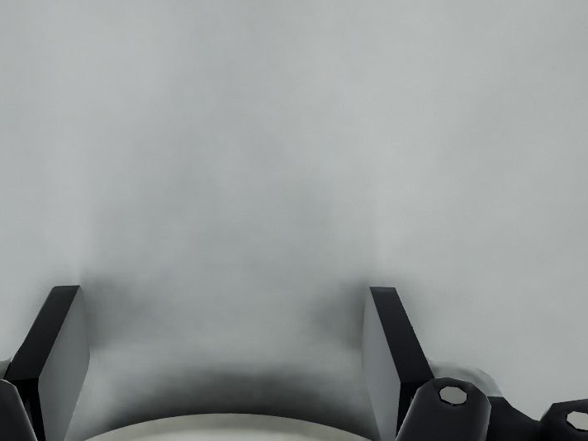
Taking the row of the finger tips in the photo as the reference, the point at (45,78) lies above it.
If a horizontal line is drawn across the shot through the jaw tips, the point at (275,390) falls below it.
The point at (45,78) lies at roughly 15 cm from the camera.
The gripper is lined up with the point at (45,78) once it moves 4 cm to the left and 5 cm up.
